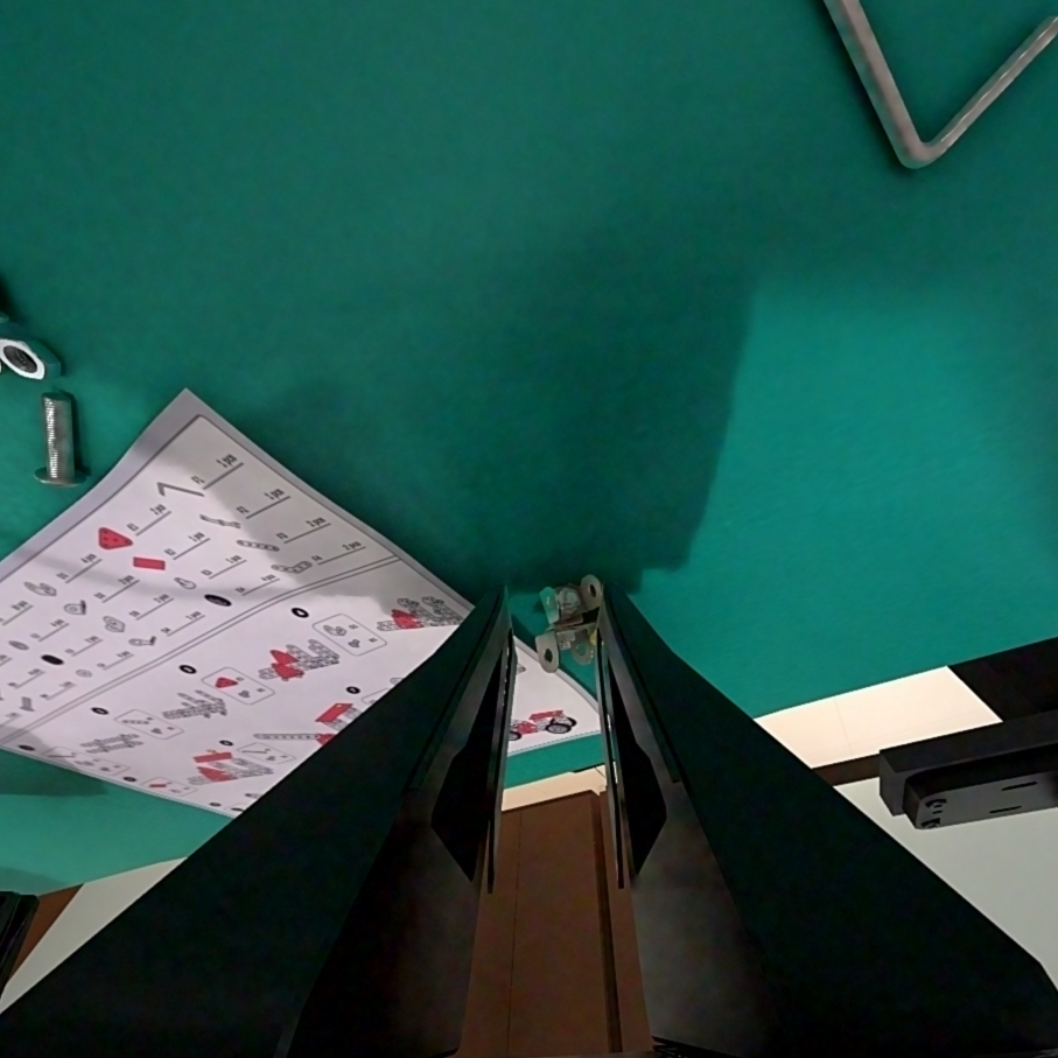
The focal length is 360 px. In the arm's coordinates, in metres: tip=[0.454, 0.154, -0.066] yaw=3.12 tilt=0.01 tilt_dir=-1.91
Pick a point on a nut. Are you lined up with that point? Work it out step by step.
Nut: pixel (15, 345)
Where the gripper would land: (552, 580)
Error right in the picture ≈ -0.094 m
Error up in the picture ≈ 0.061 m
Picture right, in the arm's axes = (cos(yaw), sin(yaw)) = (cos(3.12), sin(3.12)) = (-1.000, 0.022)
Picture up, in the arm's axes = (-sin(yaw), cos(yaw)) = (-0.022, -1.000)
Move = error right × picture right + error up × picture up = -0.094 × (-1.000, 0.022) + 0.061 × (-0.022, -1.000) = (0.093, -0.063) m
Goal = tip + move = (0.454, 0.154) + (0.093, -0.063) = (0.547, 0.091) m
Distance to move = √(0.093² + (-0.063)²) = 0.112 m
Lined up (within 0.02 m)? 0.112 ≥ 0.02, so no
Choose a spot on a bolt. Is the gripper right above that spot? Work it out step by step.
Bolt: pixel (61, 419)
Where the gripper would land: (552, 580)
Error right in the picture ≈ -0.097 m
Error up in the picture ≈ 0.049 m
Picture right, in the arm's axes = (cos(yaw), sin(yaw)) = (cos(3.12), sin(3.12)) = (-1.000, 0.022)
Picture up, in the arm's axes = (-sin(yaw), cos(yaw)) = (-0.022, -1.000)
Move = error right × picture right + error up × picture up = -0.097 × (-1.000, 0.022) + 0.049 × (-0.022, -1.000) = (0.096, -0.051) m
Goal = tip + move = (0.454, 0.154) + (0.096, -0.051) = (0.550, 0.103) m
Distance to move = √(0.096² + (-0.051)²) = 0.109 m
Lined up (within 0.02 m)? 0.109 ≥ 0.02, so no
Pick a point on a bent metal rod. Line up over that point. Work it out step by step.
Bent metal rod: pixel (862, 54)
Where the gripper would land: (552, 580)
Error right in the picture ≈ 0.044 m
Error up in the picture ≈ 0.097 m
Picture right, in the arm's axes = (cos(yaw), sin(yaw)) = (cos(3.12), sin(3.12)) = (-1.000, 0.022)
Picture up, in the arm's axes = (-sin(yaw), cos(yaw)) = (-0.022, -1.000)
Move = error right × picture right + error up × picture up = 0.044 × (-1.000, 0.022) + 0.097 × (-0.022, -1.000) = (-0.046, -0.096) m
Goal = tip + move = (0.454, 0.154) + (-0.046, -0.096) = (0.408, 0.058) m
Distance to move = √((-0.046)² + (-0.096)²) = 0.106 m
Lined up before the move (within 0.02 m)? 0.106 ≥ 0.02, so no
